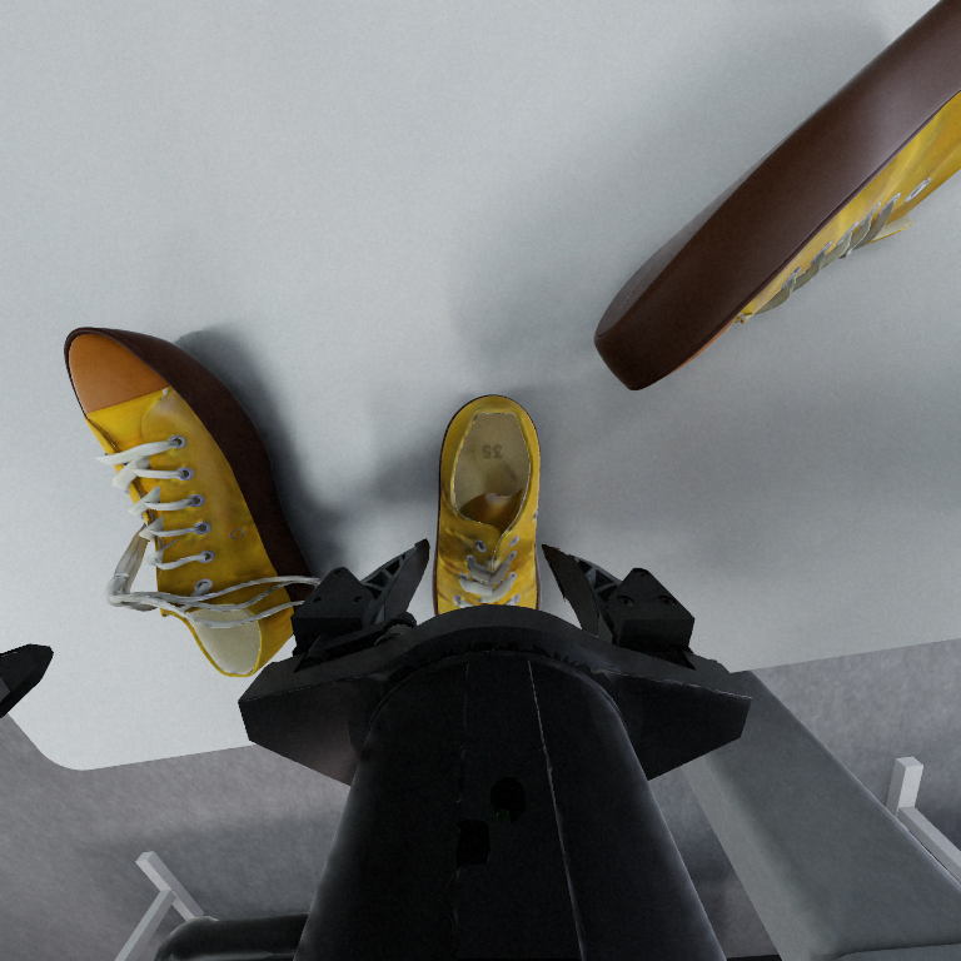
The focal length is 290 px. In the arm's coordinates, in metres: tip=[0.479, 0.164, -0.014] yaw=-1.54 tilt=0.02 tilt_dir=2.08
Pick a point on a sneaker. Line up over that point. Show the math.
Sneaker: pixel (503, 488)
Where the gripper would land: (487, 530)
Offset right in the image ≈ 0.012 m
Offset up in the image ≈ 0.033 m
Image right, in the arm's axes = (cos(yaw), sin(yaw)) = (cos(-1.54), sin(-1.54)) = (0.031, -1.000)
Image up, in the arm's axes = (-sin(yaw), cos(yaw)) = (1.000, 0.031)
Move = offset right · image right + offset up · image up = 0.012 · (0.031, -1.000) + 0.033 · (1.000, 0.031) = (0.033, -0.011) m
Goal = tip + move = (0.479, 0.164) + (0.033, -0.011) = (0.512, 0.153) m
Distance to move = √(0.033² + (-0.011)²) = 0.035 m
Lined up already (within 0.02 m)? 0.035 ≥ 0.02, so no
